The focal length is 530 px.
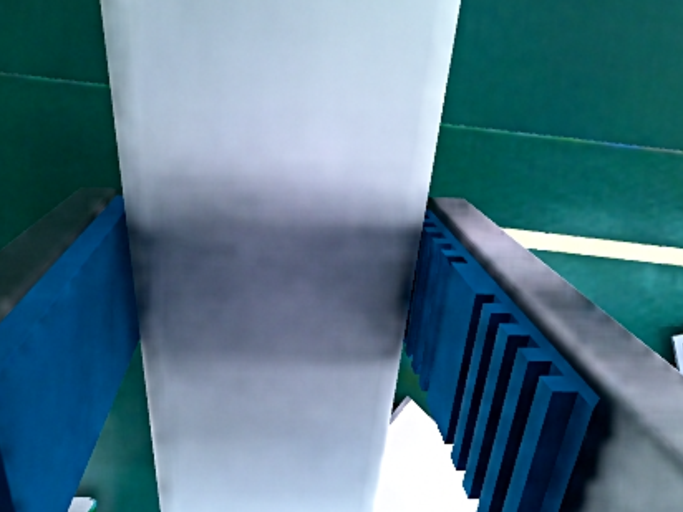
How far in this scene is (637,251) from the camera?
0.20 meters

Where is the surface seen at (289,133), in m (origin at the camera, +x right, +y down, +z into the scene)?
(-0.007, -0.015, 0.063)

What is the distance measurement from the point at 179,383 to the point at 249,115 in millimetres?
42

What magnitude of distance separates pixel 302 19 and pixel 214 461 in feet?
0.23

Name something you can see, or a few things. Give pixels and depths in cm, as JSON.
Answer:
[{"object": "long thin strip", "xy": [567, 241], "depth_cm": 19.6}]

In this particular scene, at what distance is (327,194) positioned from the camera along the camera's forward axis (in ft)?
0.22

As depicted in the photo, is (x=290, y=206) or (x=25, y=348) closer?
(x=25, y=348)

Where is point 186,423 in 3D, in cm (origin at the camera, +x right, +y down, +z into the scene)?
(-2.5, 2.7, 8.2)

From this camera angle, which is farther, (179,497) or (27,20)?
(27,20)

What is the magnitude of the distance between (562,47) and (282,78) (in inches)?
6.74

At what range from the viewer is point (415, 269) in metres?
0.08

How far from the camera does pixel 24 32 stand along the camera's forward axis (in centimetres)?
16.8

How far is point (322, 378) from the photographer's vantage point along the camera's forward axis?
8.1cm

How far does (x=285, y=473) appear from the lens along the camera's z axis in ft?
0.29

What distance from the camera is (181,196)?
0.07 meters

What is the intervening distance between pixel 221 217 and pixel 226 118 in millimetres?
13

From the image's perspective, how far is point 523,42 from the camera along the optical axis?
19.6cm

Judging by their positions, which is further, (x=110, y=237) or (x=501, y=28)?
(x=501, y=28)
